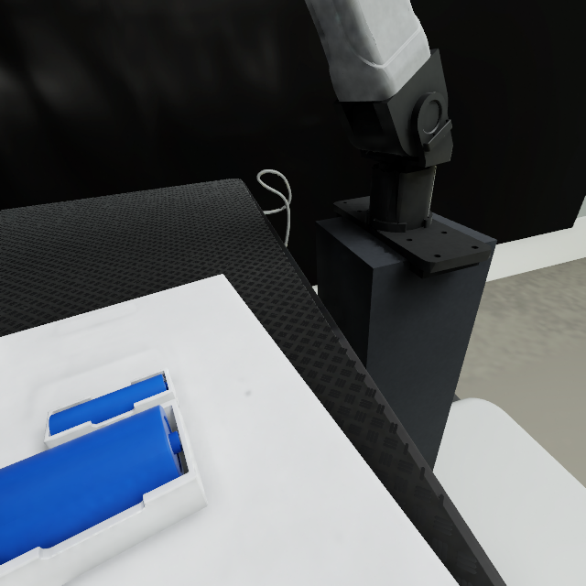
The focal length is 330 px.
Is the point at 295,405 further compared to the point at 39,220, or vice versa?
the point at 39,220

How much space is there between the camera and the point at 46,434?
0.143 m

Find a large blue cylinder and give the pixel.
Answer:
(69, 478)

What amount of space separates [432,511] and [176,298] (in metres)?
0.211

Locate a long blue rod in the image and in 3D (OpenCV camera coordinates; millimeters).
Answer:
(59, 421), at (-104, 57, 146)

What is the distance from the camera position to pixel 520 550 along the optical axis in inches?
22.72

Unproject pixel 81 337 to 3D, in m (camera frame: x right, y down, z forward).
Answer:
(-0.144, 0.030, 0.223)

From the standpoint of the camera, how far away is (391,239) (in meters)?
0.322

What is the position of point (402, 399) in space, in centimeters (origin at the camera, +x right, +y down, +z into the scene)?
(13.8, 13.4, 41.4)

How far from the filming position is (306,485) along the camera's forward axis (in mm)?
130

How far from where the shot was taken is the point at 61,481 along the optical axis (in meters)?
0.105

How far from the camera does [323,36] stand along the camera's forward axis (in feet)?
0.817

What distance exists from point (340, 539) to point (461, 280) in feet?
0.964

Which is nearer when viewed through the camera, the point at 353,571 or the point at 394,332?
the point at 353,571

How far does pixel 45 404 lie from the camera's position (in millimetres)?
175

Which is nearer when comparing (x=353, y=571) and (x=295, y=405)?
(x=353, y=571)

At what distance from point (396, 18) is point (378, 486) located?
0.291 metres

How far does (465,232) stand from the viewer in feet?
1.152

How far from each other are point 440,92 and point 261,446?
302 millimetres
